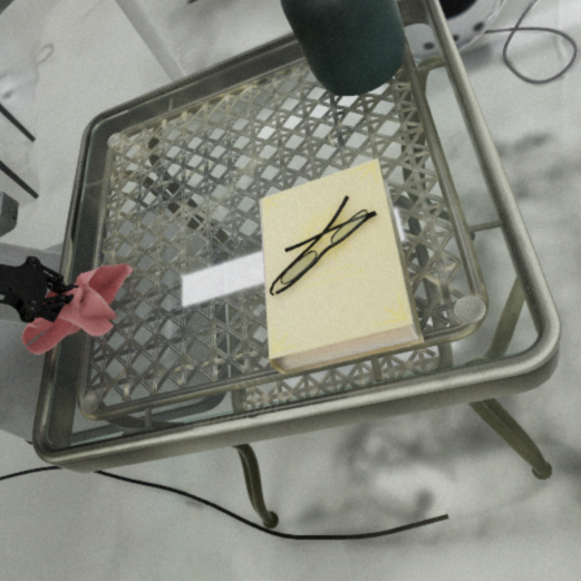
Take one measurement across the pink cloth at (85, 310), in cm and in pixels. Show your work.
Physical size ≈ 16.7 cm
Edge pixels: (41, 353), (130, 267)
Size in pixels = √((130 − 41)² + (353 − 267)²) = 124 px
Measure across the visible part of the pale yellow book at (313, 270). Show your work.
Physical size ≈ 16.2 cm
Edge pixels: (264, 282), (402, 250)
Size in pixels = √((402 − 264)² + (282 − 250)²) = 142 px
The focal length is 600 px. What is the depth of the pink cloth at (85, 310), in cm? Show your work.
Depth = focal length × physical size / size in pixels = 600 × 16.7 / 124 = 80.8 cm
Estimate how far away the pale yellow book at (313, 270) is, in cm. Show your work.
Depth = focal length × physical size / size in pixels = 600 × 16.2 / 142 = 68.5 cm
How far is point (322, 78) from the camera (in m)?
0.836
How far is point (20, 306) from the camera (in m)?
0.755
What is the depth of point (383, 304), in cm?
60.8
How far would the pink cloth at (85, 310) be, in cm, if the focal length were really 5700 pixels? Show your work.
Depth = focal length × physical size / size in pixels = 5700 × 16.7 / 124 = 767.7 cm
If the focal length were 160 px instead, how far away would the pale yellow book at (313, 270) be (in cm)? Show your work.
Depth = focal length × physical size / size in pixels = 160 × 16.2 / 142 = 18.3 cm
